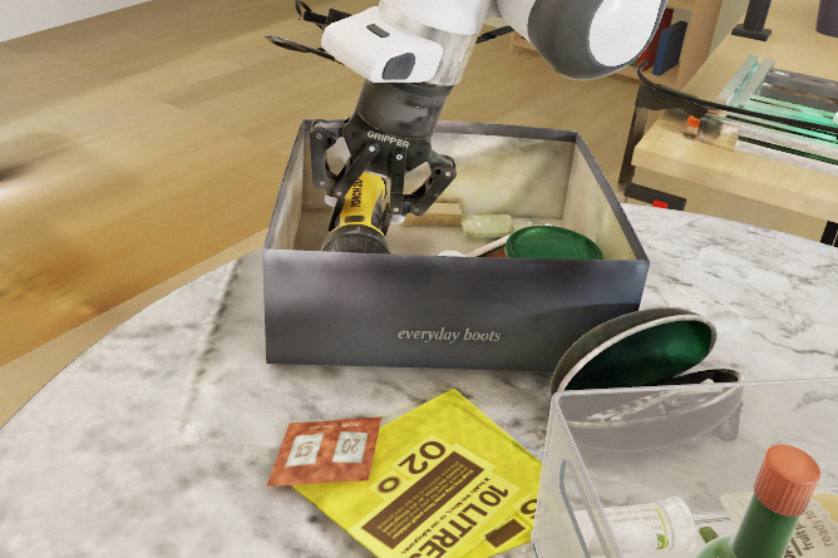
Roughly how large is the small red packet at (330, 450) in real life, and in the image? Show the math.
Physical size ≈ 7.2 cm
Edge pixels: (277, 454), (375, 448)
Size in the image = √((375 − 277)² + (454 − 448)²) = 98 px
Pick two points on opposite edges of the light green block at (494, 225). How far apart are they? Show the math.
Physical size ≈ 5.8 cm
Edge pixels: (463, 227), (514, 225)
Size in the image = √((514 − 463)² + (227 − 225)²) = 51 px
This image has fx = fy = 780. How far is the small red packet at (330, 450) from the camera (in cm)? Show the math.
Distance from the camera = focal length × physical size / size in the image = 780 × 7.2 / 98 = 57.3 cm
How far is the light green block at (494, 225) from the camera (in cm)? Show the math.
Distance from the camera = focal length × physical size / size in the image = 780 × 5.8 / 51 = 88.7 cm
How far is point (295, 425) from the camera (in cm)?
59.7
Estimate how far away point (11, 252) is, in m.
2.024
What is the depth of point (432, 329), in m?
0.649
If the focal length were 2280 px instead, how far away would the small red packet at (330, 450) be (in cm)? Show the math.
Distance from the camera = focal length × physical size / size in the image = 2280 × 7.2 / 98 = 167.5 cm
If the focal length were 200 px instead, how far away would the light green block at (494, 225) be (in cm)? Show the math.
Distance from the camera = focal length × physical size / size in the image = 200 × 5.8 / 51 = 22.7 cm
